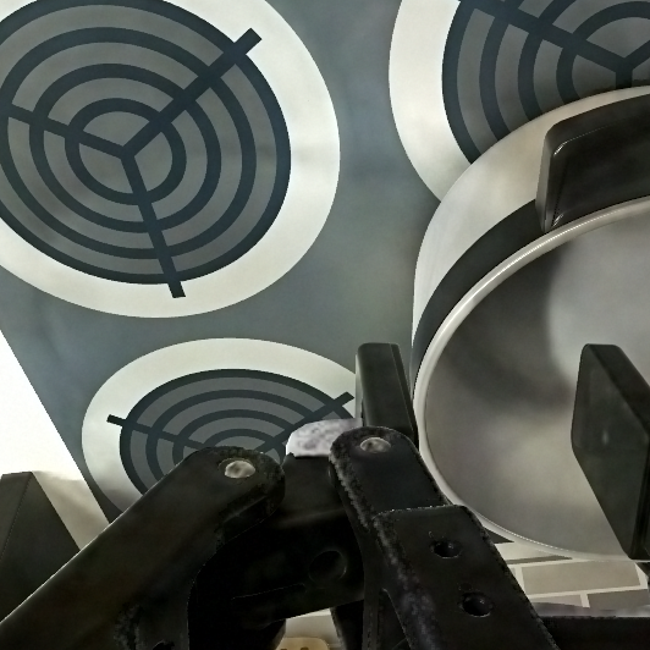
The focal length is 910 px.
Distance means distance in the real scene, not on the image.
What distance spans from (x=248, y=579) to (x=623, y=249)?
179 millimetres

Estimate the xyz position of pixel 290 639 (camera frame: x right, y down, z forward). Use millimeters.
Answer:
(-13, 119, 345)

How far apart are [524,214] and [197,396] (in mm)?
148

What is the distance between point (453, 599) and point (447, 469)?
158 mm

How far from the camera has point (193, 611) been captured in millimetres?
126

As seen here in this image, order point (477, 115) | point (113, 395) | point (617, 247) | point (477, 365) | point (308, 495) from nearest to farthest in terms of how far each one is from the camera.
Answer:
point (308, 495) < point (477, 115) < point (617, 247) < point (477, 365) < point (113, 395)

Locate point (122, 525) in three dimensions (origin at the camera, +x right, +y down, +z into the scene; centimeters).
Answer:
(-2.3, 2.3, 10.5)

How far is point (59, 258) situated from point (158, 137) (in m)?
0.054

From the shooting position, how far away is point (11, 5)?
8.72 inches

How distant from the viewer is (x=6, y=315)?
28.7 centimetres

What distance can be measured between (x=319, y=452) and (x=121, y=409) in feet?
0.634

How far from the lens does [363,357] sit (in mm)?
158

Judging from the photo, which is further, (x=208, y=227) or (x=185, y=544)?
(x=208, y=227)

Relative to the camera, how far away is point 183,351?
0.967 feet

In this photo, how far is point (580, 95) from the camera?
0.232 m

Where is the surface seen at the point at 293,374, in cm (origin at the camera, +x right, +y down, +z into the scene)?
(-1.0, 1.6, 30.0)

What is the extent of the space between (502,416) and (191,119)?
132 millimetres

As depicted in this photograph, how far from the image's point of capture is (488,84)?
23.1 cm

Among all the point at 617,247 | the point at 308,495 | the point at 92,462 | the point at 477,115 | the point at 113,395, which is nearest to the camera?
the point at 308,495

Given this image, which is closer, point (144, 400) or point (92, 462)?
point (144, 400)

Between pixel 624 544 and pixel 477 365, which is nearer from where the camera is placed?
pixel 624 544

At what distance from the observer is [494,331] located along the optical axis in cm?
28.1

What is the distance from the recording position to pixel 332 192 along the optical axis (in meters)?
0.254
